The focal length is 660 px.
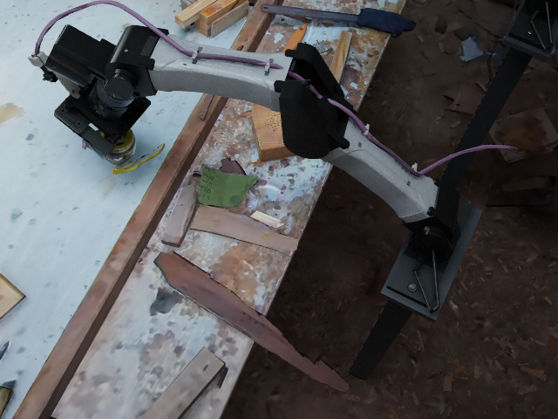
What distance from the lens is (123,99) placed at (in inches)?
36.53

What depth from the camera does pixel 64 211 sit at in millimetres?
1127

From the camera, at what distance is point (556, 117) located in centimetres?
219.6

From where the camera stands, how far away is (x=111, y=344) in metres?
1.026

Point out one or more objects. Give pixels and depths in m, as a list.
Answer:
- hand saw (388, 24): 1.339 m
- wood offcut (205, 375): 0.990 m
- green sheet (216, 182): 1.155 m
- long brown wooden beam (82, 321): 0.993 m
- long reddish-brown wood scrap (200, 291): 1.064 m

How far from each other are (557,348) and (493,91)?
0.782 m

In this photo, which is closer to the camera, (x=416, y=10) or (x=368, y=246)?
(x=368, y=246)

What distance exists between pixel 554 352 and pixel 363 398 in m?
0.566

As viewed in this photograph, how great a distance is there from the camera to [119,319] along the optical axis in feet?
3.428

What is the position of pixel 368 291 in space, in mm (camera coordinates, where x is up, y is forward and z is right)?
(-239, 1920, 259)

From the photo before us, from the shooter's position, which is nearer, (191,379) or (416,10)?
(191,379)

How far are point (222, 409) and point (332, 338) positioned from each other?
89.7 cm

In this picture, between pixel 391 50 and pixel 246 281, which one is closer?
pixel 246 281

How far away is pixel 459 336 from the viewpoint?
1879 millimetres

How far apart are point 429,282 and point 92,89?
0.604m

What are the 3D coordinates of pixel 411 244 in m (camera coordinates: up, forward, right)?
(-0.059, 1.105, 0.222)

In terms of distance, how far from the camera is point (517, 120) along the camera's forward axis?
215.3 centimetres

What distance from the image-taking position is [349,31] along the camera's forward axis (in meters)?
1.346
